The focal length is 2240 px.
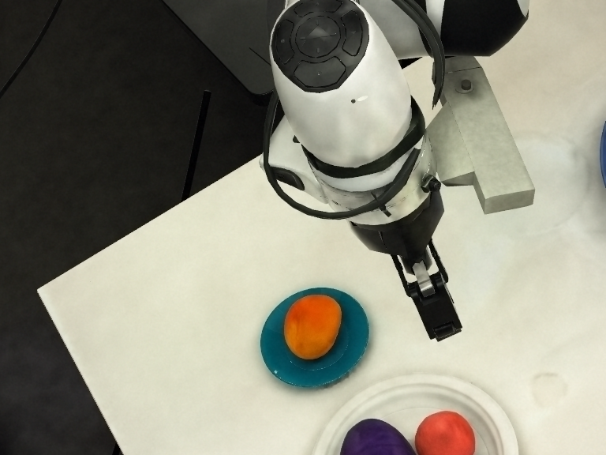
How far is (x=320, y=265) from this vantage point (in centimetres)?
201.2

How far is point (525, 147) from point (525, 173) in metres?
0.398

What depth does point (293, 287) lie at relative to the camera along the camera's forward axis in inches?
79.00

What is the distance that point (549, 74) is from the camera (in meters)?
2.058

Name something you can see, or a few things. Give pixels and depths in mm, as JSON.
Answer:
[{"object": "orange toy fruit", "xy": [308, 332], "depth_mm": 1924}]

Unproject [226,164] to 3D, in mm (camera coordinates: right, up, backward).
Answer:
(-106, 86, -3069)

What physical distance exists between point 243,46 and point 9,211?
979 mm

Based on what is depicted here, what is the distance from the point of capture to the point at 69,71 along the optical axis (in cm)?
322.9

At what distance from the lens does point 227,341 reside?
78.49 inches

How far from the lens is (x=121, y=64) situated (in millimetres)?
3211

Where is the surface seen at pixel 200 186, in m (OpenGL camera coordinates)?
(-0.141, 0.056, -3.060)

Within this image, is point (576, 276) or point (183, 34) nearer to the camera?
point (576, 276)

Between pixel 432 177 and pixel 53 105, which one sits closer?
pixel 432 177

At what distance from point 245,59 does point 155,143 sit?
0.921 metres

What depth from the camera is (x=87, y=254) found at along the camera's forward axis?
120.00 inches

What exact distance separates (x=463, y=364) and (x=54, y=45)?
1482 millimetres

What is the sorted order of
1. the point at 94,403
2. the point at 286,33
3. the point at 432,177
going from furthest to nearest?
the point at 94,403
the point at 432,177
the point at 286,33

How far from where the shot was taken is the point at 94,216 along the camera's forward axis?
3080 millimetres
